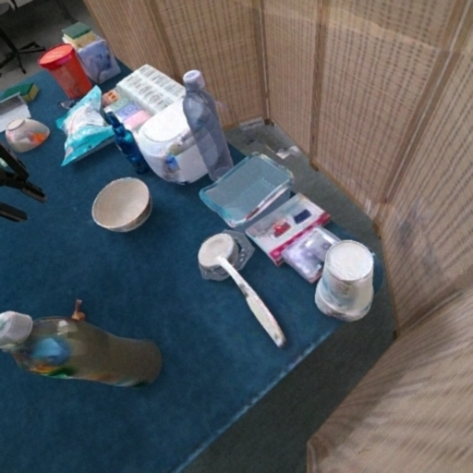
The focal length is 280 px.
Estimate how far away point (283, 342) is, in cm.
39.6
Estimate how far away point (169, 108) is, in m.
0.565
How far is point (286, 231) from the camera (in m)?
0.485
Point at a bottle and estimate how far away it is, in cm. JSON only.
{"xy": [138, 367], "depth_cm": 36.6}
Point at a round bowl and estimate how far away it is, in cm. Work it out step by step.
Location: (115, 210)
Endpoints: (93, 204), (152, 204)
Size in the image = 152 - 93 = 59 px
Real size ~ 12.0 cm
Distance from the camera = focal length * real size / size in the image = 280 * 12.0 / 59 = 56.9 cm
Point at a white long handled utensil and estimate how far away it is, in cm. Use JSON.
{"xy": [224, 263], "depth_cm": 44.9}
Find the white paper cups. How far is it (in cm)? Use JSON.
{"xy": [354, 301], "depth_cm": 35.5}
